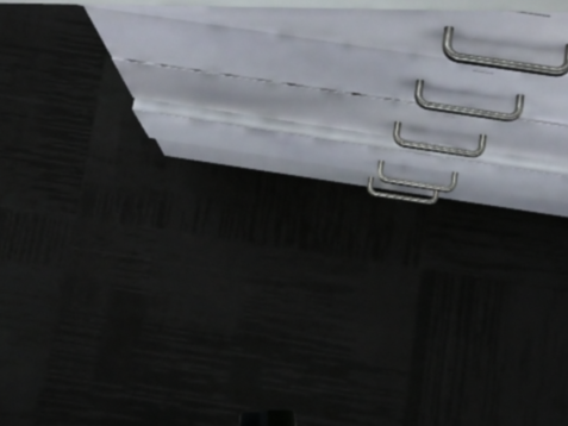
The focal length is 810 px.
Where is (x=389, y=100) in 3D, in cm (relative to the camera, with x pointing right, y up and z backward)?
(11.6, 12.3, -88.3)

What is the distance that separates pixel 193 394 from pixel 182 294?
0.168 m

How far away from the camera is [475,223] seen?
139.7cm

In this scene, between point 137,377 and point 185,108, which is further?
point 137,377

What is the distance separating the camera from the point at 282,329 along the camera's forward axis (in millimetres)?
1359

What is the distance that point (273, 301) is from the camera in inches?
53.85

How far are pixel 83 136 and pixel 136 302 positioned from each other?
31.2 centimetres

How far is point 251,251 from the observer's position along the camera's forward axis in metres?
1.385

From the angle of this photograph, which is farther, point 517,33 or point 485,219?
point 485,219

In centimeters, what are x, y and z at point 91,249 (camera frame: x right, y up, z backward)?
(-33.2, -6.3, -138.2)

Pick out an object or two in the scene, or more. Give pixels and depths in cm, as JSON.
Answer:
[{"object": "counter drawer", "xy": [561, 145], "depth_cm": 94.3}]

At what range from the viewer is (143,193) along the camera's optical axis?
55.27 inches

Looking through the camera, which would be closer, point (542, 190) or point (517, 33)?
point (517, 33)

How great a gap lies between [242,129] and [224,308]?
1.406ft

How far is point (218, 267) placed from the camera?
4.523 feet

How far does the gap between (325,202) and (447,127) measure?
0.481m

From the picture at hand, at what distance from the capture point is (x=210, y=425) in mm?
1328

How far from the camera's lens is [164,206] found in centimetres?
139.9
